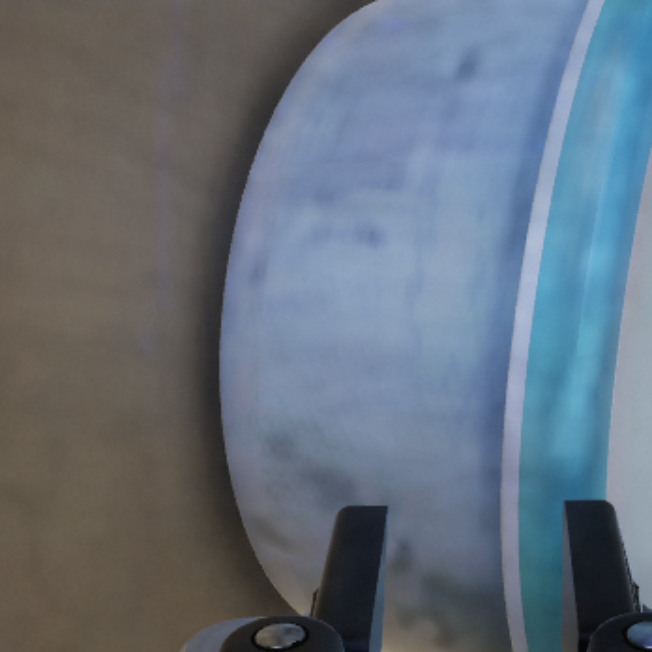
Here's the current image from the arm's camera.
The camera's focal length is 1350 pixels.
Input: Out of the spot at <220, 208> and the spot at <328, 328>, which is closer to the end effector? Answer in a sentence.
Output: The spot at <328, 328>, it's closer.
Input: find the forward offset of the spot at <261, 109> from the fingertips along the tool axis
Tell me briefly.
Output: Around 8.9 centimeters to go.
Input: How should I move — left/right, up/down — so the gripper aims at the spot at <261, 109>? Answer in a sentence.
Output: It needs 3.8 centimeters left and 5.0 centimeters up.
